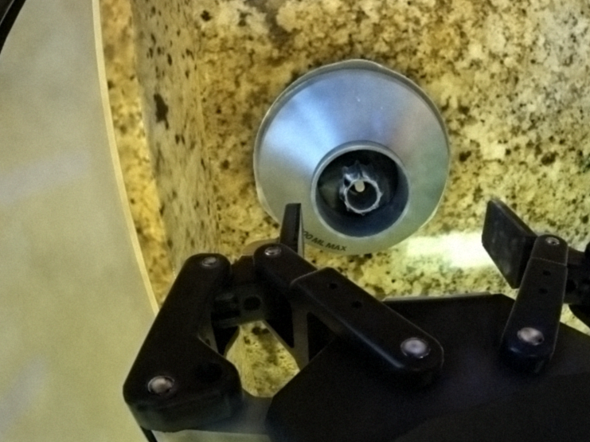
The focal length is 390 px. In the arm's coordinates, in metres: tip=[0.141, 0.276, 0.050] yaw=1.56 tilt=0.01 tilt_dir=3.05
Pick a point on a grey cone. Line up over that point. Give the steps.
Grey cone: pixel (357, 166)
Where the gripper would land: (374, 167)
Gap right in the image ≈ -0.012 m
Gap up in the image ≈ 0.006 m
Image right, in the arm's axes = (cos(yaw), sin(yaw)) = (cos(1.56), sin(1.56)) = (0.011, 1.000)
Image up, in the arm's axes = (-sin(yaw), cos(yaw)) = (-1.000, 0.011)
Move = gap right · image right + gap up · image up = -0.012 · (0.011, 1.000) + 0.006 · (-1.000, 0.011) = (-0.006, -0.012) m
Target = tip + move = (0.141, 0.276) + (-0.006, -0.012) = (0.135, 0.264) m
Distance to move = √((-0.006)² + (-0.012)²) = 0.013 m
Lined up before the move (within 0.02 m)? 0.013 < 0.02, so yes
